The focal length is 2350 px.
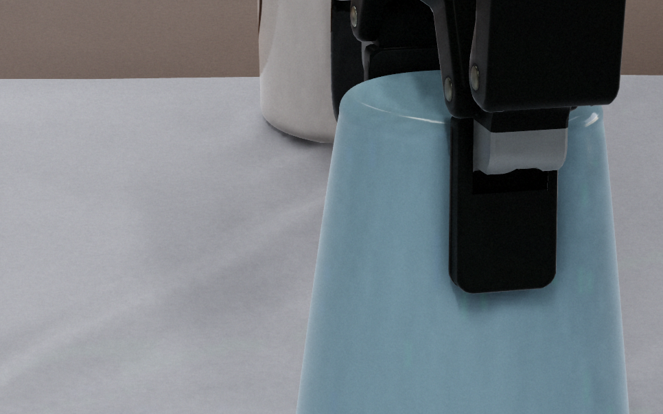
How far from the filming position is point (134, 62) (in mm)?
932

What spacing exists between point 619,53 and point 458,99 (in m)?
0.036

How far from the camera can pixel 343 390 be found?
51.3 cm

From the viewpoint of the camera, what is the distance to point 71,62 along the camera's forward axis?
0.931 metres

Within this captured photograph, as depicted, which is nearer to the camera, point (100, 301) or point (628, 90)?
point (100, 301)

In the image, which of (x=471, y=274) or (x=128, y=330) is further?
(x=128, y=330)

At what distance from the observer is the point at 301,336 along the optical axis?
61.8 centimetres

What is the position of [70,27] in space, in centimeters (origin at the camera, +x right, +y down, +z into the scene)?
(-11.0, -7.6, 99.4)

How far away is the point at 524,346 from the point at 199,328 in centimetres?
14.4

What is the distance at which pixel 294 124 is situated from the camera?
80.5 centimetres

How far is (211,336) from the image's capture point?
0.618 metres

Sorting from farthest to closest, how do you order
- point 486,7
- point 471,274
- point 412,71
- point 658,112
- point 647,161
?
point 658,112, point 647,161, point 412,71, point 471,274, point 486,7

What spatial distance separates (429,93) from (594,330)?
64 mm

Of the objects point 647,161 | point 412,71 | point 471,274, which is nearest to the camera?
point 471,274

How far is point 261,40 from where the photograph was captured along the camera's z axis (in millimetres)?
817

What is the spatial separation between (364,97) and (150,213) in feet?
0.717

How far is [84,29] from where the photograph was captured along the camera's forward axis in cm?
99.2

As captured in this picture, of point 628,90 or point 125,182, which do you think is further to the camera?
point 628,90

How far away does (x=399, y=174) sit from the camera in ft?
1.636

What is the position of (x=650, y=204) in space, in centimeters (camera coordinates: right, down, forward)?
(10.0, -0.1, 74.1)

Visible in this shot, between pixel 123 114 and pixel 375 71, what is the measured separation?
0.988 feet

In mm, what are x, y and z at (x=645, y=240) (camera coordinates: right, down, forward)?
(94, 10, 705)

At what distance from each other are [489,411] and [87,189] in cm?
27.5
